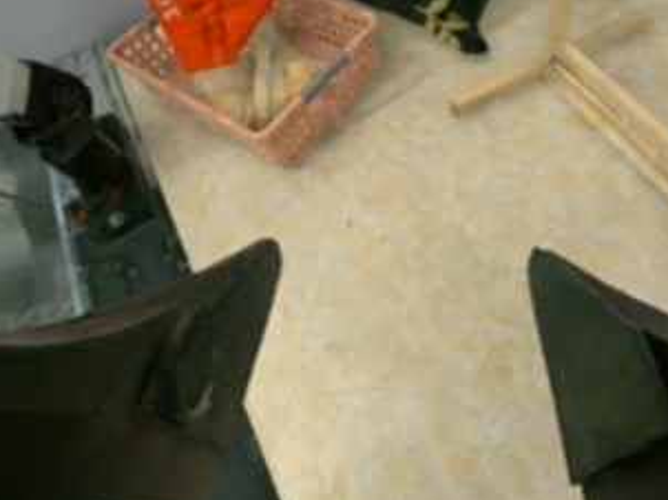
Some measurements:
I'd like the distance from the camera to the pink basket located at (282, 151). Report lengths in cm. 49.4 centimeters.
Estimate how far from the lens the point at (120, 392) is. Report lengths in cm. 8.4 centimeters.
Is distance camera to the point at (461, 255) smaller than 24 centimeters? (Y/N) N.
Which sits closer to the camera, the point at (58, 368) or the point at (116, 91), in this frame? The point at (58, 368).
quick q: the point at (171, 12) under 20 centimeters from the cam? (Y/N) N.
Distance, the pink basket located at (282, 151) to the point at (120, 392)? Report lengths in cm. 43.3 centimeters.
Range to the point at (67, 372)? Report lengths in cm. 7.2 centimeters.
